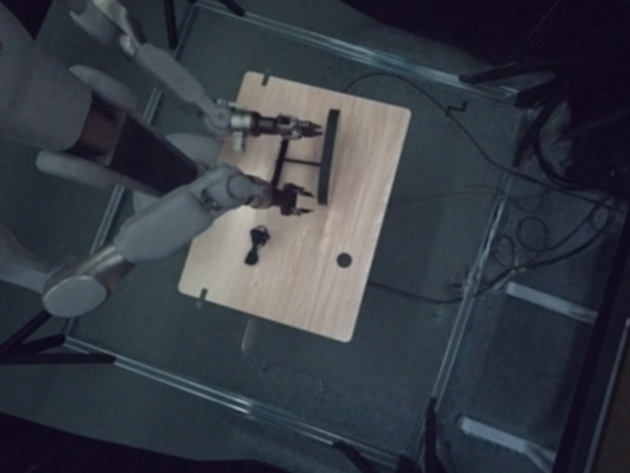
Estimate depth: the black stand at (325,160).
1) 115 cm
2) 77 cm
2) 77 cm
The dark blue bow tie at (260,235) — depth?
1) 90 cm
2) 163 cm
1) 90 cm
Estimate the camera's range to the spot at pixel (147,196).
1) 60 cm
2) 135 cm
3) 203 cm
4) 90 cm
2) 135 cm
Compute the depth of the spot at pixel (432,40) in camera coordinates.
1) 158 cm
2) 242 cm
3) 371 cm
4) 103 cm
1) 158 cm
